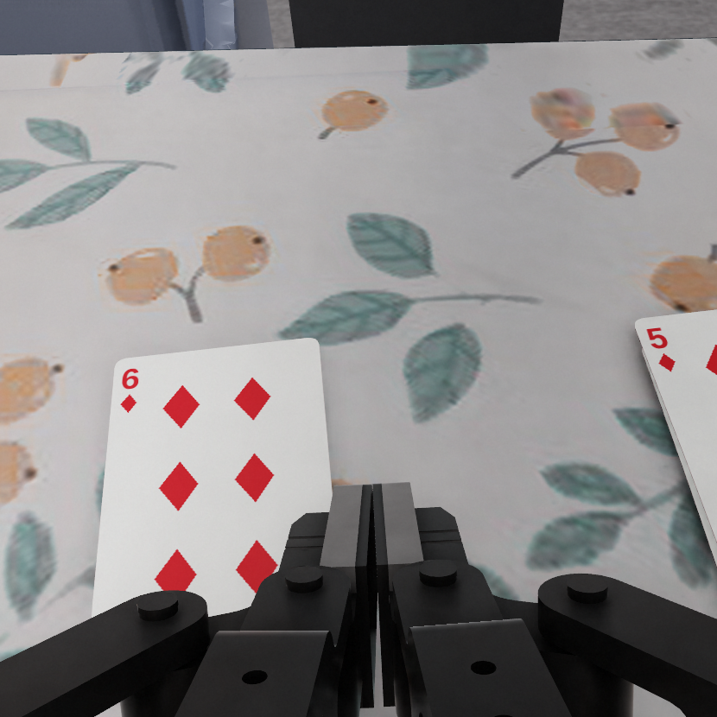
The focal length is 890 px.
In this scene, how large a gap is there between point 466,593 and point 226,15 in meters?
0.565

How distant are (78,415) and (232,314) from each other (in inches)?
2.05

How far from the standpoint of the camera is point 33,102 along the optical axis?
0.332 metres

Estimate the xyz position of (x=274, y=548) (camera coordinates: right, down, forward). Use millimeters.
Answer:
(-20, 45, 210)

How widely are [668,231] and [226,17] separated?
42.4 centimetres

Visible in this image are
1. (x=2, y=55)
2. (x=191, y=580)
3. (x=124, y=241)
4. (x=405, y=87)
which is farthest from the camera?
(x=2, y=55)

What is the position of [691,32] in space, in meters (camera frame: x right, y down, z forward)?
(0.606, -0.593, 1.626)

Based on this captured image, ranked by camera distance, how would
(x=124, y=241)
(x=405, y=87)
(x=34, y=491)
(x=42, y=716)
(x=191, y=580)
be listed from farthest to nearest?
(x=405, y=87) > (x=124, y=241) > (x=34, y=491) > (x=191, y=580) > (x=42, y=716)

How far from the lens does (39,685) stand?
0.314 ft

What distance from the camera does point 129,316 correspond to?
0.263 meters

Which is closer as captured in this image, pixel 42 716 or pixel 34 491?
pixel 42 716

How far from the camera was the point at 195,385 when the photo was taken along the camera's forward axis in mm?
242

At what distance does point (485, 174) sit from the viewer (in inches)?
11.50

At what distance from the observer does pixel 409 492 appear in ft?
0.494

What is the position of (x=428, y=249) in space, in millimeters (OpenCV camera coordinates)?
(22, -33, 273)

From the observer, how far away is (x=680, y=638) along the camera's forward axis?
3.87 inches

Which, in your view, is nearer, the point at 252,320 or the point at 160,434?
the point at 160,434

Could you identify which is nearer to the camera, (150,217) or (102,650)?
(102,650)

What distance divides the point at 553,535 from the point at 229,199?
153 mm

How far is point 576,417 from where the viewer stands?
231 mm

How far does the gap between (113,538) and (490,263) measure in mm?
133

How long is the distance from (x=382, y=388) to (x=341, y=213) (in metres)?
0.071

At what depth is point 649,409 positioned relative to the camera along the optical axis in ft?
0.760
